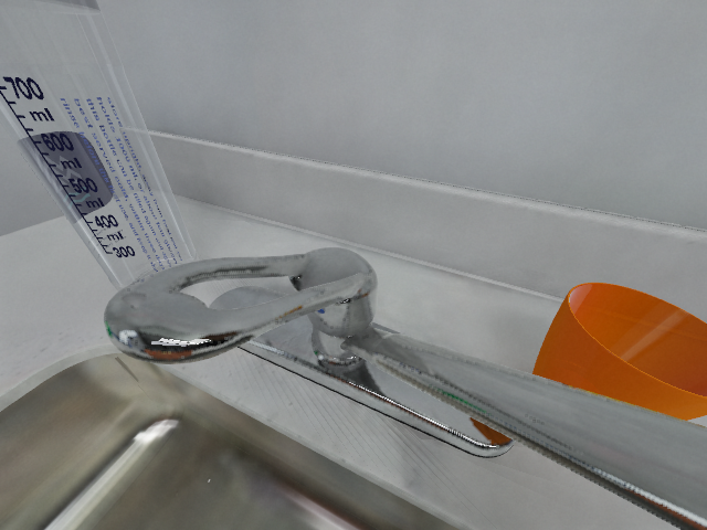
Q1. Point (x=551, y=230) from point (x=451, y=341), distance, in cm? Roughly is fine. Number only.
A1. 14

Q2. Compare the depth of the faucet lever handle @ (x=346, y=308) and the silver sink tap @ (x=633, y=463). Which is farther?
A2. faucet lever handle

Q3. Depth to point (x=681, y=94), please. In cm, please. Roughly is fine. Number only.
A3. 17

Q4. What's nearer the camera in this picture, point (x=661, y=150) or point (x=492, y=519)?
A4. point (x=492, y=519)

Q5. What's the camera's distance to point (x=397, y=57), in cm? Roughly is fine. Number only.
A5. 22

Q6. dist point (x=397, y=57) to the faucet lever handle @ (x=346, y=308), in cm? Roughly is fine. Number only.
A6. 23

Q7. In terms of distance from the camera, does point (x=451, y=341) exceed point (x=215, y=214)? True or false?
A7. False

